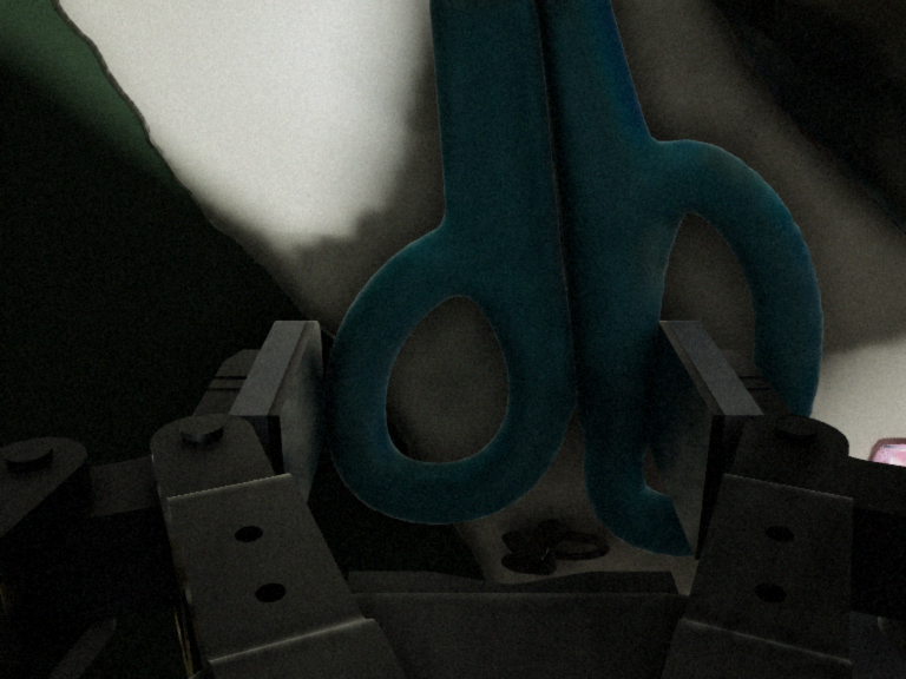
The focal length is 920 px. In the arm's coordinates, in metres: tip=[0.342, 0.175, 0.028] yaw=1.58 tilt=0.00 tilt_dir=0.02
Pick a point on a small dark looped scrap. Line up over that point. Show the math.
Small dark looped scrap: at (550, 528)
Going straight down, the gripper lands at: (481, 326)
Error right in the picture ≈ 0.014 m
Error up in the picture ≈ -0.043 m
Picture right, in the arm's axes = (cos(yaw), sin(yaw)) = (cos(1.58), sin(1.58)) = (-0.009, 1.000)
Picture up, in the arm's axes = (-sin(yaw), cos(yaw)) = (-1.000, -0.009)
Move = error right * picture right + error up * picture up = 0.014 * (-0.009, 1.000) + (-0.043) * (-1.000, -0.009) = (0.043, 0.014) m
New position = tip + move = (0.342, 0.175) + (0.043, 0.014) = (0.385, 0.189) m
Distance to move = sqrt(0.043^2 + 0.014^2) = 0.045 m
Lined up to begin with (within 0.02 m)? 0.045 >= 0.02, so no
